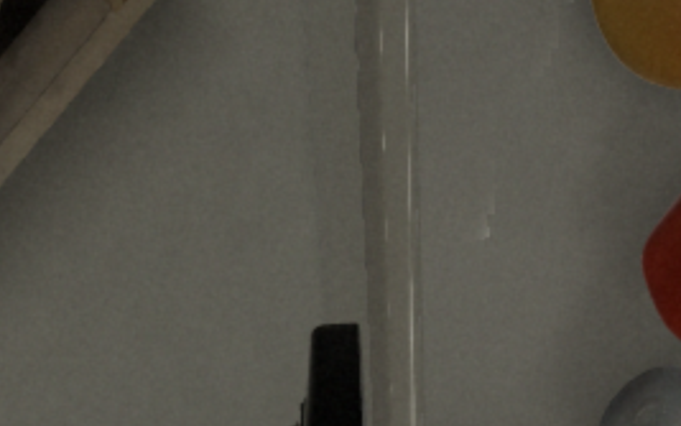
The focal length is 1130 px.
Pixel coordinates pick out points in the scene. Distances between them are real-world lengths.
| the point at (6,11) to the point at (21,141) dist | 0.059 m |
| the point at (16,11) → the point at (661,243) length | 0.174 m |
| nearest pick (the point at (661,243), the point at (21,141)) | The point at (21,141) |
